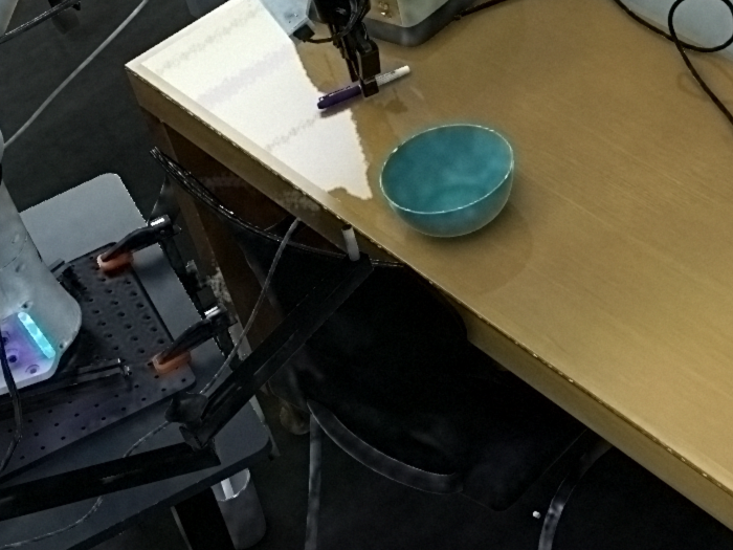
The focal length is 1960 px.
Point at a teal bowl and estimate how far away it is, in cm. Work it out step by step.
Location: (444, 167)
Opposite edges: (380, 180), (512, 180)
Span in the image = 512 - 380 = 132 px
Physical span: about 17.3 cm
Distance from the camera = focal length * physical span / span in the image = 1960 * 17.3 / 132 = 256.9 cm
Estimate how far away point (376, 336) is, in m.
2.442
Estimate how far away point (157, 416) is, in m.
2.263
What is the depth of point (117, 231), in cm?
250.4
